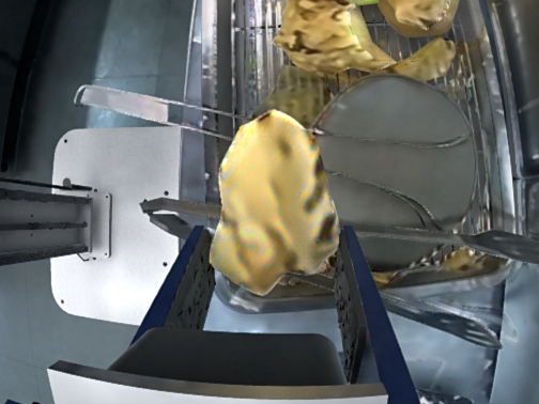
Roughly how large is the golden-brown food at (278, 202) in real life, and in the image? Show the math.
Physical size ≈ 6.3 cm
Endpoints: (268, 291), (289, 115)
Size in pixels = √((289 − 268)² + (291 − 115)²) = 177 px
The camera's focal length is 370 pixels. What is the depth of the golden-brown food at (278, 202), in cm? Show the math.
Depth = focal length × physical size / size in pixels = 370 × 6.3 / 177 = 13.2 cm
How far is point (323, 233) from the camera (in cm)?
12.4
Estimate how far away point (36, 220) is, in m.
0.65
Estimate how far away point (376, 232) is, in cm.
25.7
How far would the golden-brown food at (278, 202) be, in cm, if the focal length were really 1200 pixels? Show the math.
Depth = focal length × physical size / size in pixels = 1200 × 6.3 / 177 = 42.7 cm
